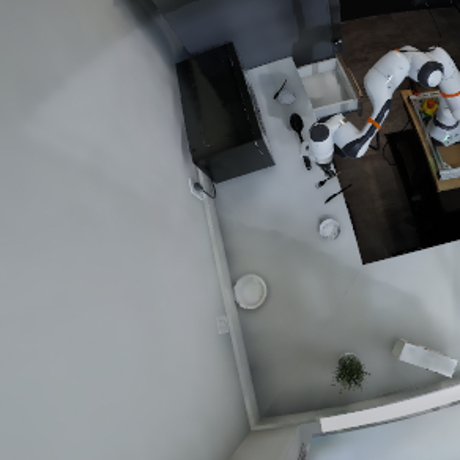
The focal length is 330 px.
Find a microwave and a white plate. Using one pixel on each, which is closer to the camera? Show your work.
Microwave: pixel (216, 82), depth ≈ 131.6 cm
White plate: pixel (252, 287), depth ≈ 150.0 cm
Comparison: 131.6 < 150.0
Closer: microwave
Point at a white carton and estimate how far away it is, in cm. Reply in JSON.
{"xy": [416, 358], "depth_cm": 110.0}
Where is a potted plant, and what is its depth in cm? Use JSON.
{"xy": [352, 370], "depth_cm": 114.4}
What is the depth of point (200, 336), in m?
1.124
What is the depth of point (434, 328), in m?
1.246
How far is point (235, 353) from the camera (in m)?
1.393
